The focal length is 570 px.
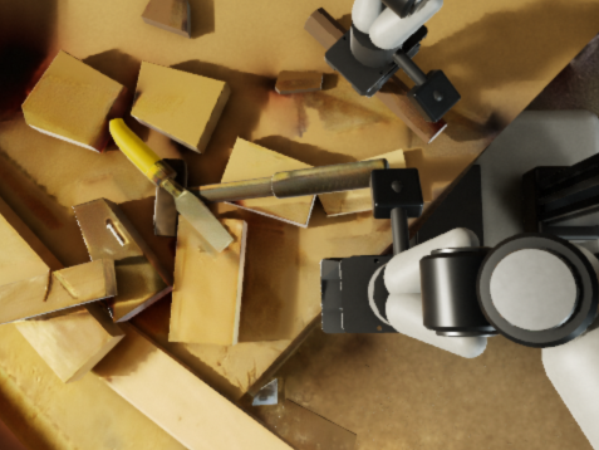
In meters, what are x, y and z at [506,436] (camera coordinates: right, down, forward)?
(0.509, 0.520, 1.440)

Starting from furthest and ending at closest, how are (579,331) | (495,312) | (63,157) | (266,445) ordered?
(63,157)
(266,445)
(495,312)
(579,331)

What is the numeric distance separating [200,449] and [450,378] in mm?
925

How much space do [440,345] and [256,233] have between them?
1.219 ft

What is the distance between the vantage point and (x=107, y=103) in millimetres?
714

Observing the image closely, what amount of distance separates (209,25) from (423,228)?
729 mm

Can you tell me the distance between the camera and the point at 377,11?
56.0 centimetres

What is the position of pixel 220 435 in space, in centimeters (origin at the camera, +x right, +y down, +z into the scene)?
(-9.5, 25.2, 68.8)

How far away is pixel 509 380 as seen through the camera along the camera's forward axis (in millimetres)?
1455

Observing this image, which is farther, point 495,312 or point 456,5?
point 456,5

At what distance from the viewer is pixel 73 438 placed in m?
0.709

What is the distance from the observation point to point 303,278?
0.722 m

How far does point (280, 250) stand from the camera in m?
0.727

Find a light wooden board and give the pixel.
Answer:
[241,431]

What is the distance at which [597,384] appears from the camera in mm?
302

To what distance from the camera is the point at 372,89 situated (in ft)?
2.149

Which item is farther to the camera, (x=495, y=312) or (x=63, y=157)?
(x=63, y=157)

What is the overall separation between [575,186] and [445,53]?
0.451m
